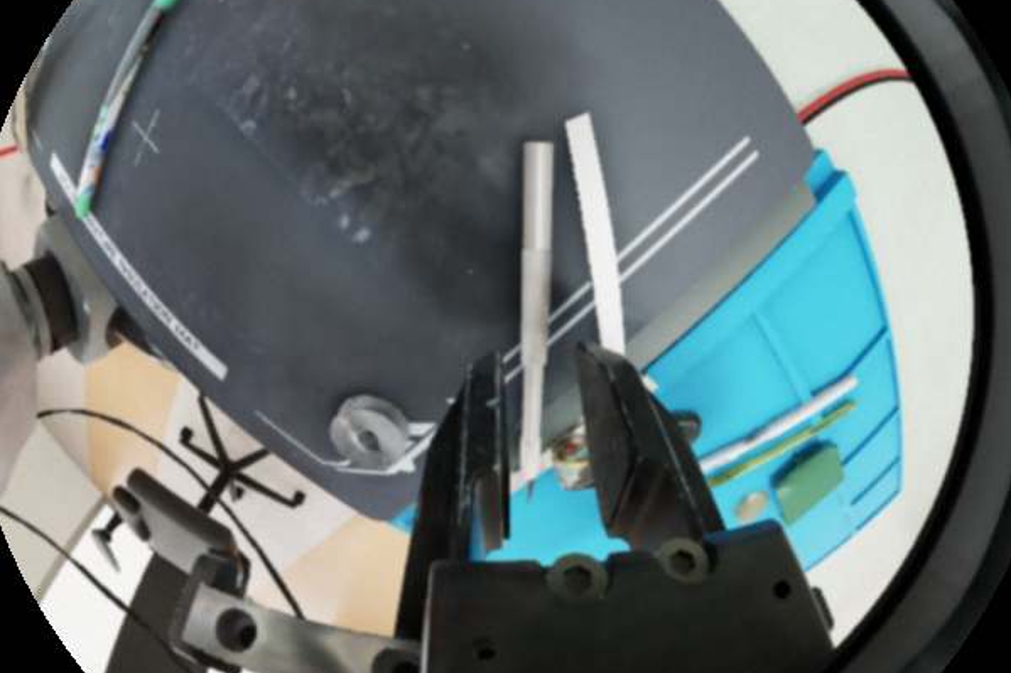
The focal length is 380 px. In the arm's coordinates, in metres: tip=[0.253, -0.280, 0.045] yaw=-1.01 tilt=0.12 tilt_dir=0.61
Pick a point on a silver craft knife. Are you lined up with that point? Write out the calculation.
Silver craft knife: pixel (540, 161)
Spot straight below the gripper: (535, 340)
Gap right in the picture ≈ 0.001 m
Gap up in the picture ≈ 0.052 m
Picture right, in the arm's axes = (cos(yaw), sin(yaw)) = (cos(-1.01), sin(-1.01)) = (0.532, -0.847)
Picture up, in the arm's axes = (-sin(yaw), cos(yaw)) = (0.847, 0.532)
Move = gap right × picture right + gap up × picture up = 0.001 × (0.532, -0.847) + 0.052 × (0.847, 0.532) = (0.045, 0.027) m
Target = tip + move = (0.253, -0.280) + (0.045, 0.027) = (0.298, -0.253) m
Length of the move = √(0.045² + 0.027²) = 0.052 m
Lined up (within 0.02 m)? 0.052 ≥ 0.02, so no
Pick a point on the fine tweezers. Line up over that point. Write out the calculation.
Fine tweezers: pixel (598, 258)
Spot straight below the gripper: (535, 340)
Gap right in the picture ≈ 0.018 m
Gap up in the picture ≈ 0.024 m
Picture right, in the arm's axes = (cos(yaw), sin(yaw)) = (cos(-1.01), sin(-1.01)) = (0.532, -0.847)
Picture up, in the arm's axes = (-sin(yaw), cos(yaw)) = (0.847, 0.532)
Move = gap right × picture right + gap up × picture up = 0.018 × (0.532, -0.847) + 0.024 × (0.847, 0.532) = (0.030, -0.002) m
Target = tip + move = (0.253, -0.280) + (0.030, -0.002) = (0.283, -0.282) m
Length of the move = √(0.030² + (-0.002)²) = 0.030 m
Already lined up (within 0.02 m)? 0.030 ≥ 0.02, so no
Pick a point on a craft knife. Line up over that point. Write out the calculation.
Craft knife: pixel (797, 415)
Spot straight below the gripper: (535, 340)
Gap right in the picture ≈ 0.147 m
Gap up in the picture ≈ -0.059 m
Picture right, in the arm's axes = (cos(yaw), sin(yaw)) = (cos(-1.01), sin(-1.01)) = (0.532, -0.847)
Picture up, in the arm's axes = (-sin(yaw), cos(yaw)) = (0.847, 0.532)
Move = gap right × picture right + gap up × picture up = 0.147 × (0.532, -0.847) + (-0.059) × (0.847, 0.532) = (0.028, -0.156) m
Target = tip + move = (0.253, -0.280) + (0.028, -0.156) = (0.281, -0.436) m
Length of the move = √(0.028² + (-0.156)²) = 0.158 m
Already lined up (within 0.02 m)? 0.158 ≥ 0.02, so no
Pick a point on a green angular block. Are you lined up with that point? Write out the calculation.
Green angular block: pixel (817, 466)
Spot straight below the gripper: (535, 340)
Gap right in the picture ≈ 0.187 m
Gap up in the picture ≈ -0.102 m
Picture right, in the arm's axes = (cos(yaw), sin(yaw)) = (cos(-1.01), sin(-1.01)) = (0.532, -0.847)
Picture up, in the arm's axes = (-sin(yaw), cos(yaw)) = (0.847, 0.532)
Move = gap right × picture right + gap up × picture up = 0.187 × (0.532, -0.847) + (-0.102) × (0.847, 0.532) = (0.013, -0.213) m
Target = tip + move = (0.253, -0.280) + (0.013, -0.213) = (0.266, -0.493) m
Length of the move = √(0.013² + (-0.213)²) = 0.213 m
Lined up (within 0.02 m)? 0.213 ≥ 0.02, so no
